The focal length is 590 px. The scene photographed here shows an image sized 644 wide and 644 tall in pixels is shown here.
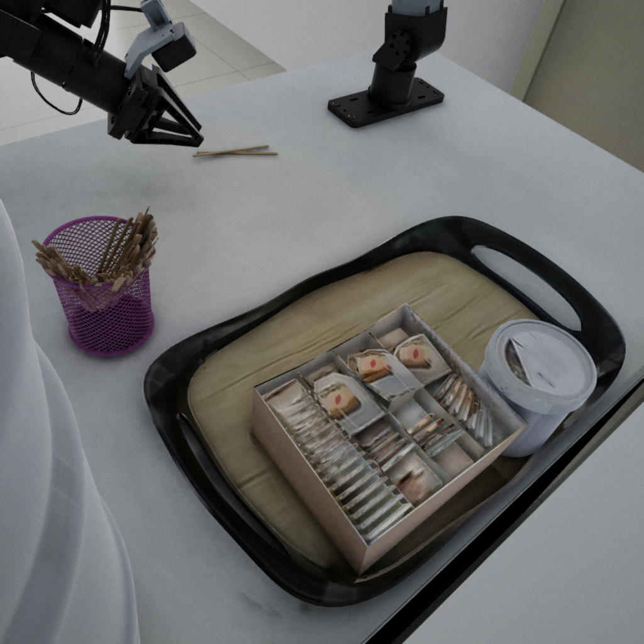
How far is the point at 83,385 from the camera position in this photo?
534 millimetres

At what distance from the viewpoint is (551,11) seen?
1746 millimetres

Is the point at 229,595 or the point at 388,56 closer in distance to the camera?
the point at 229,595

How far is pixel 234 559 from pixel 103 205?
445 millimetres

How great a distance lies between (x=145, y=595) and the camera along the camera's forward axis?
427 mm

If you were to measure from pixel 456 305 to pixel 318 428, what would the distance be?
271 millimetres

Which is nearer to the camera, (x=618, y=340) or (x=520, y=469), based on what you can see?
(x=520, y=469)

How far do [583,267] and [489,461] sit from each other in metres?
0.36

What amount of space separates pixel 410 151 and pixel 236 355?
0.46 metres

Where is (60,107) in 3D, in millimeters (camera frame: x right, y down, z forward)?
(-1044, -854, 2366)

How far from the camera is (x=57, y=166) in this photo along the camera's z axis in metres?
0.74

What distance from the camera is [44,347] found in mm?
556

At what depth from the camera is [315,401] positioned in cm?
47.1

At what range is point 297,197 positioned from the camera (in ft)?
2.49

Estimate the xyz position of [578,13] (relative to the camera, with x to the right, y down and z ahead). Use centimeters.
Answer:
(73.6, -88.6, 170.4)

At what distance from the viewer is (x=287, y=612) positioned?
0.43 m

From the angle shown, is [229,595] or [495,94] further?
[495,94]
